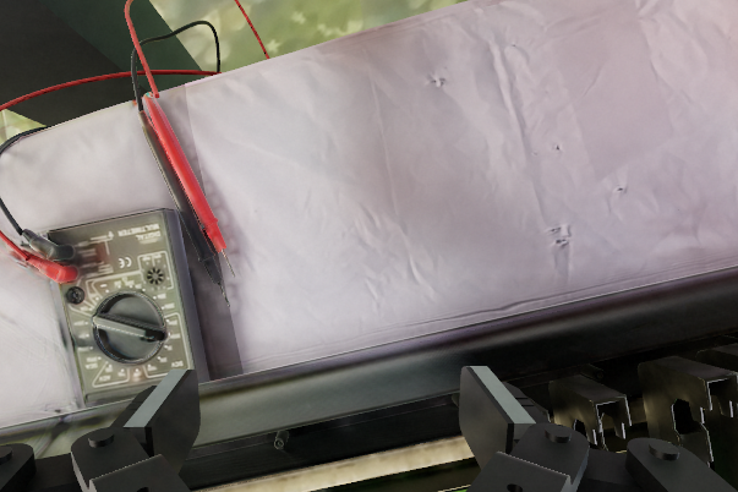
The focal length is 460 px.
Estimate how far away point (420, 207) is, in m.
0.255
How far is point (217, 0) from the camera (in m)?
0.806
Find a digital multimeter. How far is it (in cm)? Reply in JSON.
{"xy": [126, 302], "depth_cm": 24.7}
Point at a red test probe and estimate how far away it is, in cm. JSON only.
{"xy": [167, 134], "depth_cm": 25.2}
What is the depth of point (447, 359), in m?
0.218
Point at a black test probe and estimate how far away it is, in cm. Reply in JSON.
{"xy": [163, 156], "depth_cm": 25.2}
